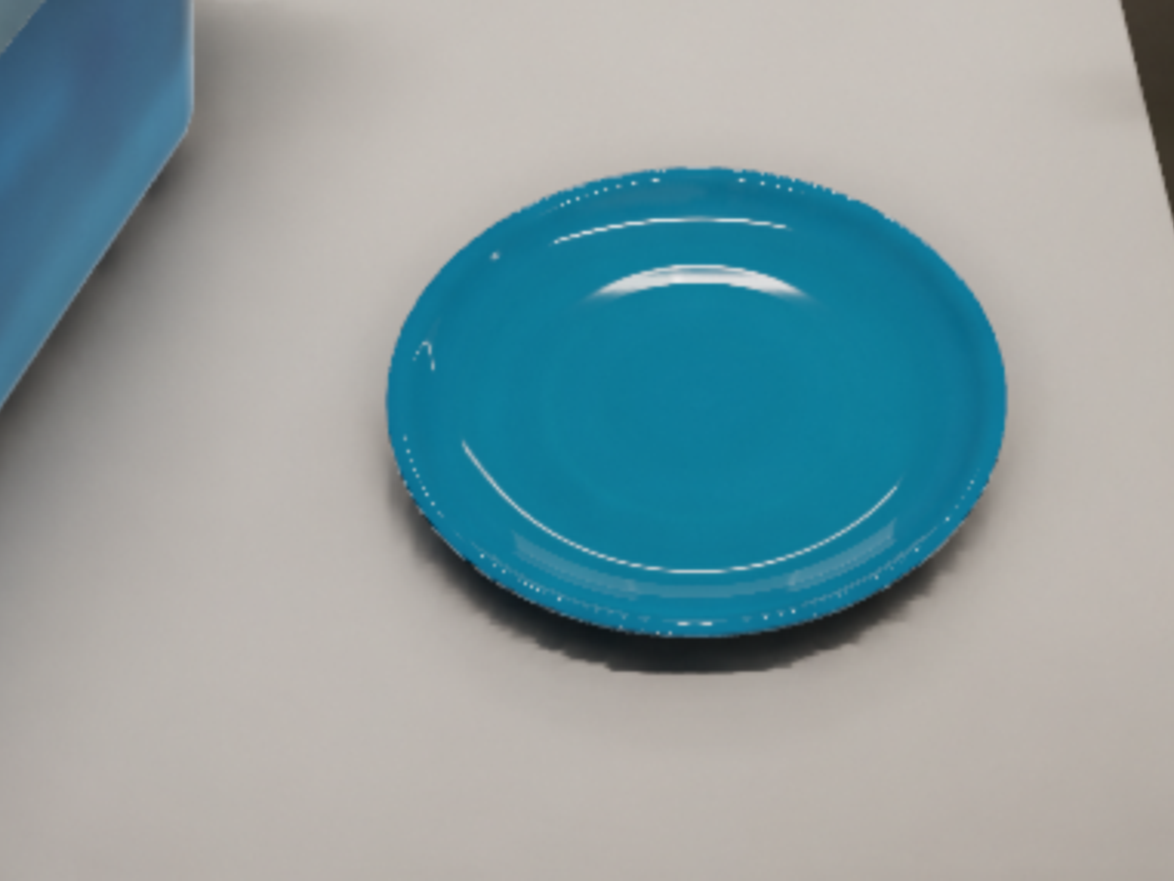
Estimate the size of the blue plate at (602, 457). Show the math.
Actual span ≈ 9.9 cm
Edge pixels: (385, 401), (1006, 401)
Apparent span = 1006 - 385 = 621 px
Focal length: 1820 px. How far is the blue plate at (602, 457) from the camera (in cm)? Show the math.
Depth = focal length * actual span / apparent span = 1820 * 9.9 / 621 = 29.0 cm
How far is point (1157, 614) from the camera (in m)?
0.277
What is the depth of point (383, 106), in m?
0.354
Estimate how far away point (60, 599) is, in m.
0.274
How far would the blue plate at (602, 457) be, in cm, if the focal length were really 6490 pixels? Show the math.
Depth = focal length * actual span / apparent span = 6490 * 9.9 / 621 = 103.5 cm
